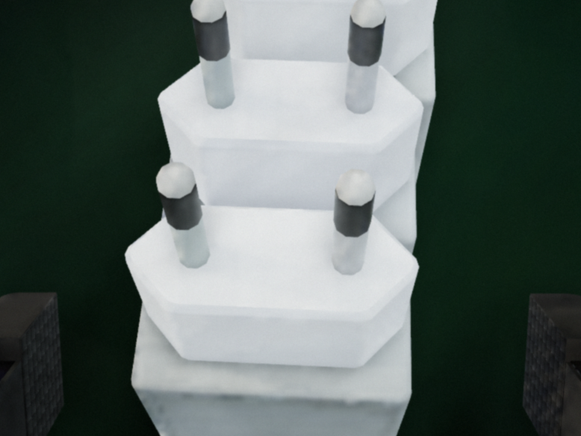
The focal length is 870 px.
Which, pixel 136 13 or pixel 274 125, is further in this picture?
pixel 136 13

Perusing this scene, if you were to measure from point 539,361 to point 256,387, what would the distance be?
41mm

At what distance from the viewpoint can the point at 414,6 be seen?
126 millimetres

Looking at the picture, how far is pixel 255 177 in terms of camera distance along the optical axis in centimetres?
11.8

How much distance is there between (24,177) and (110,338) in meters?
0.043

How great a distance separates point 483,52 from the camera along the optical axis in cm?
20.1

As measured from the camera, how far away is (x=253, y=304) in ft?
0.329

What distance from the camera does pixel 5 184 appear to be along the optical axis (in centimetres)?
18.6

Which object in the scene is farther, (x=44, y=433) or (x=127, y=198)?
(x=127, y=198)

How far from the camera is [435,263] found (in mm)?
176

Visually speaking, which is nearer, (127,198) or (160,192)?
(160,192)

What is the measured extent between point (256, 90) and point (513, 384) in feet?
0.273

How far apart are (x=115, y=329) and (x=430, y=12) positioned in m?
0.086

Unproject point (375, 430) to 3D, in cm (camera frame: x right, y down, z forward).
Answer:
(1.2, 3.0, 12.6)

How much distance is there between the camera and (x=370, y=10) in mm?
96

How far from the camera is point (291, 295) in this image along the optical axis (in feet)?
0.330

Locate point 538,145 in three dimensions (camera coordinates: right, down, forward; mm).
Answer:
(54, -16, 189)
